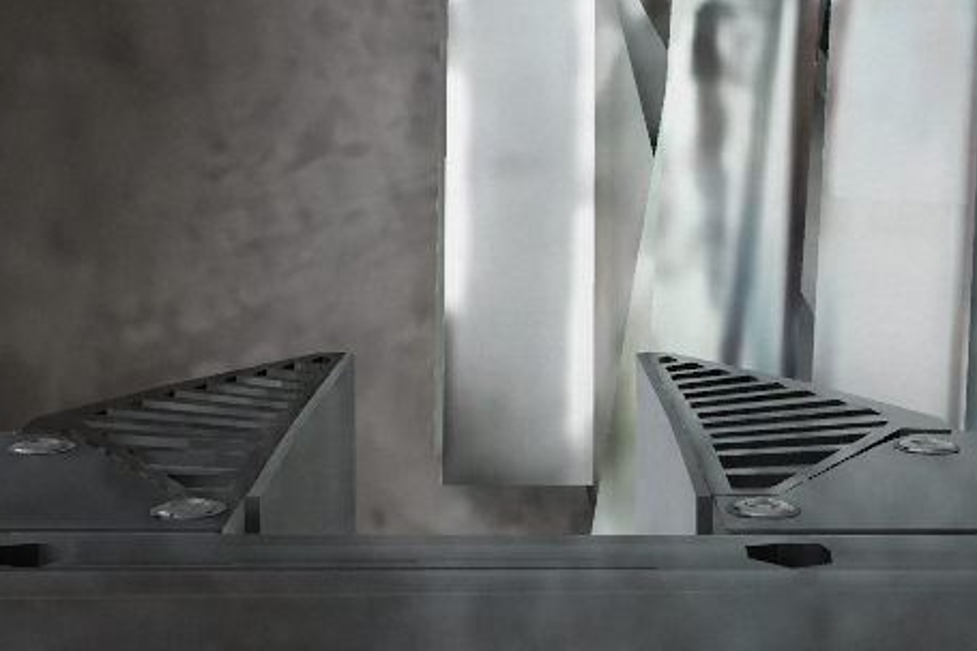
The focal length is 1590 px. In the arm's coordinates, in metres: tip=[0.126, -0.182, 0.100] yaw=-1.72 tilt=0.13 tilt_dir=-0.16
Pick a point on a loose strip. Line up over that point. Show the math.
Loose strip: pixel (752, 168)
Going straight down, the gripper lands at: (497, 462)
Offset right in the picture ≈ 0.033 m
Offset up in the picture ≈ 0.036 m
Picture right, in the arm's axes = (cos(yaw), sin(yaw)) = (cos(-1.72), sin(-1.72)) = (-0.149, -0.989)
Picture up, in the arm's axes = (-sin(yaw), cos(yaw)) = (0.989, -0.149)
Move = offset right · picture right + offset up · picture up = 0.033 · (-0.149, -0.989) + 0.036 · (0.989, -0.149) = (0.031, -0.038) m
New position = tip + move = (0.126, -0.182) + (0.031, -0.038) = (0.157, -0.220) m
Distance to move = √(0.031² + (-0.038)²) = 0.049 m
Lined up to begin with (within 0.02 m)? 0.049 ≥ 0.02, so no
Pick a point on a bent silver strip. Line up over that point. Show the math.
Bent silver strip: pixel (542, 323)
Going straight down, the gripper lands at: (497, 462)
Offset right in the picture ≈ 0.006 m
Offset up in the picture ≈ 0.017 m
Picture right, in the arm's axes = (cos(yaw), sin(yaw)) = (cos(-1.72), sin(-1.72)) = (-0.149, -0.989)
Picture up, in the arm's axes = (-sin(yaw), cos(yaw)) = (0.989, -0.149)
Move = offset right · picture right + offset up · picture up = 0.006 · (-0.149, -0.989) + 0.017 · (0.989, -0.149) = (0.016, -0.008) m
New position = tip + move = (0.126, -0.182) + (0.016, -0.008) = (0.142, -0.190) m
Distance to move = √(0.016² + (-0.008)²) = 0.018 m
Lined up to begin with (within 0.02 m)? 0.018 < 0.02, so yes
